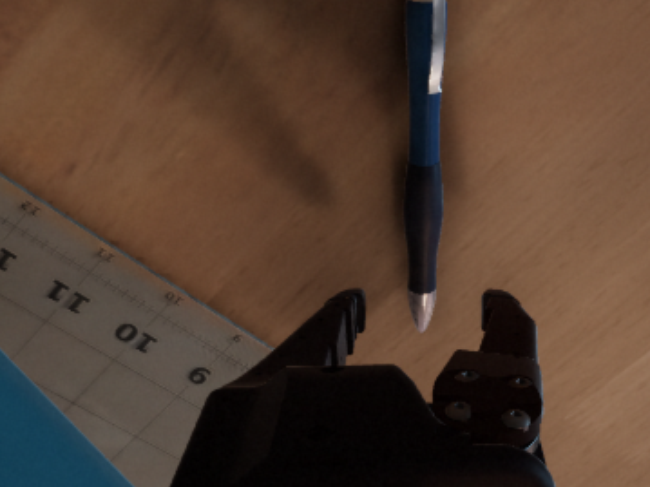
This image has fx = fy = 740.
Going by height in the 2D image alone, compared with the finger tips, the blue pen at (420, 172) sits higher.
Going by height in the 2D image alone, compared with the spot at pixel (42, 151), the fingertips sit lower.
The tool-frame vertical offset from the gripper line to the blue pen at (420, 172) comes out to 4 cm up.
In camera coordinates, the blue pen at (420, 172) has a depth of 21 cm.
